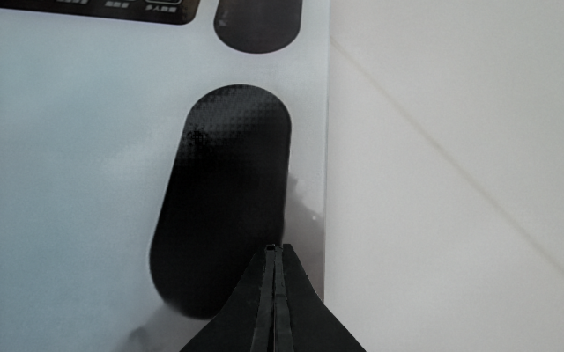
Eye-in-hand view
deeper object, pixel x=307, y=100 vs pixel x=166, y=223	pixel x=307, y=100
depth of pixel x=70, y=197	10.9 cm
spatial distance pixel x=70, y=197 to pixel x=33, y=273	2.8 cm
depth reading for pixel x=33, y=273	9.7 cm
